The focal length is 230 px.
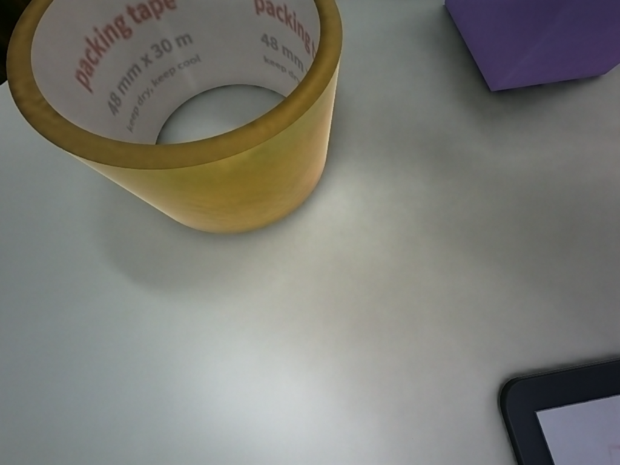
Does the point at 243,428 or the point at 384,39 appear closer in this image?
the point at 243,428

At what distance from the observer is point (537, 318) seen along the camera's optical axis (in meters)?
0.090

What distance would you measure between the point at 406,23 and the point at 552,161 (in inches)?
4.27

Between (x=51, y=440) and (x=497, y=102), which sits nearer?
(x=51, y=440)

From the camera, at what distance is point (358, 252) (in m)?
0.096

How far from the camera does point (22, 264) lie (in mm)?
92

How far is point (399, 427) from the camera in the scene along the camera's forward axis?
79 millimetres

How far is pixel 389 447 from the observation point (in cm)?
7.8

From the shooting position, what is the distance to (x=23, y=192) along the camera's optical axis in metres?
0.101

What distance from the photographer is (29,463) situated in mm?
75

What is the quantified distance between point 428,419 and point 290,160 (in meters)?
0.097

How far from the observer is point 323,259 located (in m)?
0.095

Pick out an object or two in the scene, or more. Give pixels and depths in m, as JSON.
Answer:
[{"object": "clipboard", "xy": [525, 397], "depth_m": 0.079}, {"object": "yellow tape roll", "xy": [247, 177], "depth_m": 0.061}]

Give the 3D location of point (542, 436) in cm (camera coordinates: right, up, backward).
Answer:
(7.6, -6.7, -7.6)

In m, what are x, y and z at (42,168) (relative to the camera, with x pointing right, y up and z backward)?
(-0.120, 0.029, -0.105)

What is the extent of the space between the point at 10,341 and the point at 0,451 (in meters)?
0.034

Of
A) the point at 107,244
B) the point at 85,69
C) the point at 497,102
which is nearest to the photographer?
the point at 85,69

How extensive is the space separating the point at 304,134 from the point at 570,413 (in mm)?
124
